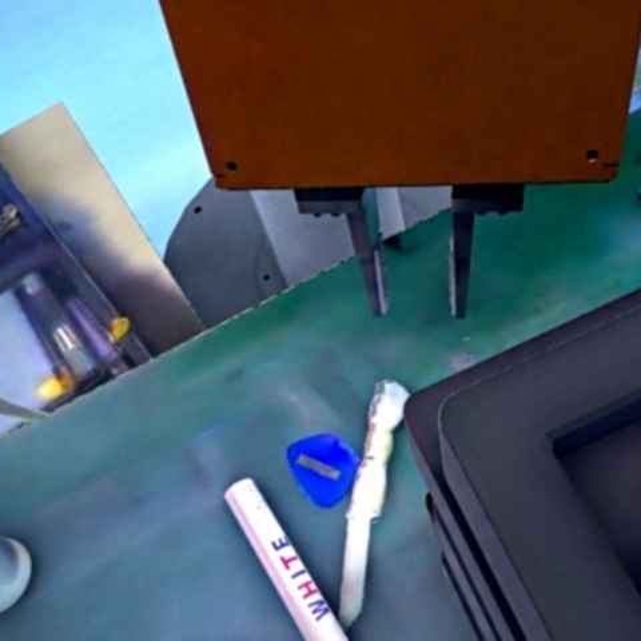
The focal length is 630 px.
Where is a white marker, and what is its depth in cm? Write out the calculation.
Location: (301, 588)
Endpoints: (269, 575), (299, 557)
Apparent span = sqrt((299 - 269)^2 + (575 - 557)^2) = 35 px
Real span ≈ 1.6 cm
Depth = focal length * real span / apparent span = 630 * 1.6 / 35 = 28.8 cm
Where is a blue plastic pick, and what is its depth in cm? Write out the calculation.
Location: (318, 493)
Endpoints: (296, 440), (348, 492)
Apparent span = sqrt((348 - 296)^2 + (492 - 440)^2) = 74 px
Real span ≈ 4.0 cm
Depth = focal length * real span / apparent span = 630 * 4.0 / 74 = 34.1 cm
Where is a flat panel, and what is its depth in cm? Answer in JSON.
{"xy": [75, 305], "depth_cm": 60.1}
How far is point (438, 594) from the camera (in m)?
0.30
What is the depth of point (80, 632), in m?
0.32
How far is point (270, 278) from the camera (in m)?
0.89
